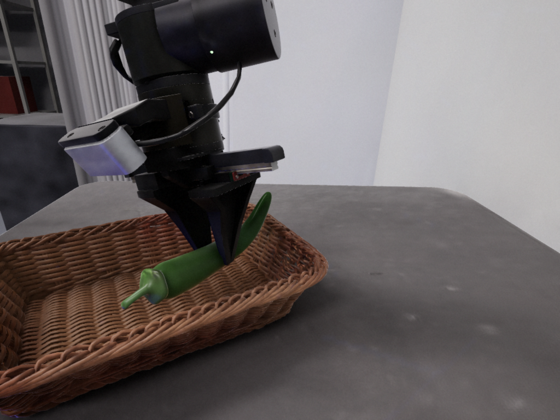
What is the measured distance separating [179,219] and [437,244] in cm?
36.8

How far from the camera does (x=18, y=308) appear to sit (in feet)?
0.96

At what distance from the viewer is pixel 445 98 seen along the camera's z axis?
78.1 cm

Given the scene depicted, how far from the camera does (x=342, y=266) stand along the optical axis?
413 millimetres

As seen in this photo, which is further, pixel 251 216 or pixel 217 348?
pixel 251 216

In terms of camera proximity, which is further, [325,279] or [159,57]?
[325,279]

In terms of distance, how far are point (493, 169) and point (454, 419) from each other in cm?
51.6

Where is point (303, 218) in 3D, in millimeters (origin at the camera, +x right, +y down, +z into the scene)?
(40, 14, 546)

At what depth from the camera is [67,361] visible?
0.627ft

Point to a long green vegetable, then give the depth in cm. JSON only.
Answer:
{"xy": [175, 282], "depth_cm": 24.1}

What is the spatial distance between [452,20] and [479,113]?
271 millimetres

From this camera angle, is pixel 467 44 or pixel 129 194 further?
pixel 467 44

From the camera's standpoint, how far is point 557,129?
0.48 meters

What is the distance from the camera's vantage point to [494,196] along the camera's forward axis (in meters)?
0.60

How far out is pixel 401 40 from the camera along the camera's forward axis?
41.71 inches

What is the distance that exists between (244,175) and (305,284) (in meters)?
0.10

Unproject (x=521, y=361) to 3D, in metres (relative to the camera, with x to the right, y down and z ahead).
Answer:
(0.207, 0.130, 0.282)

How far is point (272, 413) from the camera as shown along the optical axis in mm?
232
